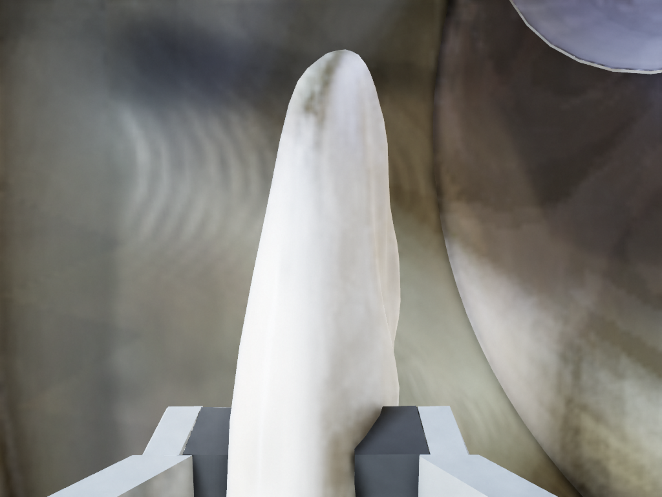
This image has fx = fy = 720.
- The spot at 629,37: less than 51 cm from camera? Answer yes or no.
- yes
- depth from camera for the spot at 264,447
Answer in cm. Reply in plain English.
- 8.0 cm.
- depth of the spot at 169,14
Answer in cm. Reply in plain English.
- Close to 25.0 cm.
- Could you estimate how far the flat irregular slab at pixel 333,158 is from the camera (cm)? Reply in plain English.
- Approximately 9.4 cm.
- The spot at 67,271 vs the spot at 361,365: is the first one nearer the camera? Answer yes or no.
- no
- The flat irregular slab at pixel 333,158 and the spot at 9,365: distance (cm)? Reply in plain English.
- approx 13.9 cm
